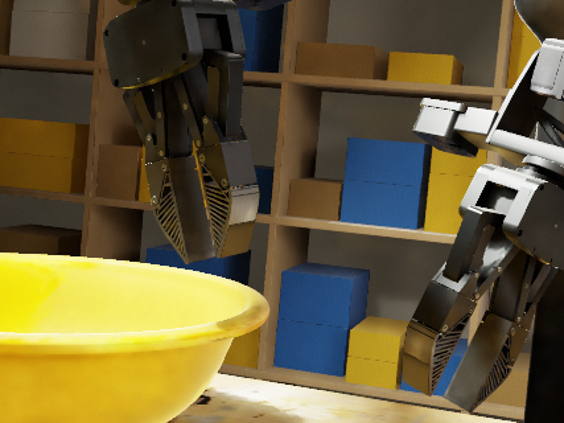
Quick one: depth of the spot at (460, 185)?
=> ~256.2 cm
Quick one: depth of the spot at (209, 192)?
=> ~64.4 cm
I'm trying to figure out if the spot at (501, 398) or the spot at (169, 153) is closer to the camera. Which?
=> the spot at (169, 153)
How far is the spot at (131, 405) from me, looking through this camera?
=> ~65.7 cm
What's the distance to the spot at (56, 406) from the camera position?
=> ~62.7 cm
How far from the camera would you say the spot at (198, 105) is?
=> ~65.1 cm
